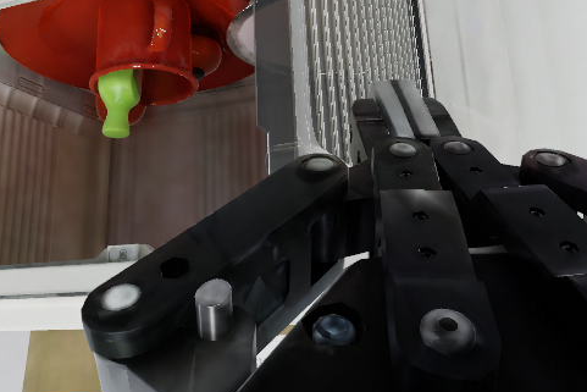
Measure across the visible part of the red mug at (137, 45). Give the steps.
Actual span ≈ 7.7 cm
Edges: (97, 45), (191, 45)
Span in pixels = 191 − 97 = 94 px
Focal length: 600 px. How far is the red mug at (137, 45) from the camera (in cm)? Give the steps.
Depth = focal length × actual span ÷ span in pixels = 600 × 7.7 ÷ 94 = 49.1 cm
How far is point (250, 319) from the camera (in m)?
0.091
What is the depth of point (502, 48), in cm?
31.2
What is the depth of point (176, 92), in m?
0.542
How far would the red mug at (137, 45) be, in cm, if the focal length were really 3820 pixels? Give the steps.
Depth = focal length × actual span ÷ span in pixels = 3820 × 7.7 ÷ 94 = 312.9 cm
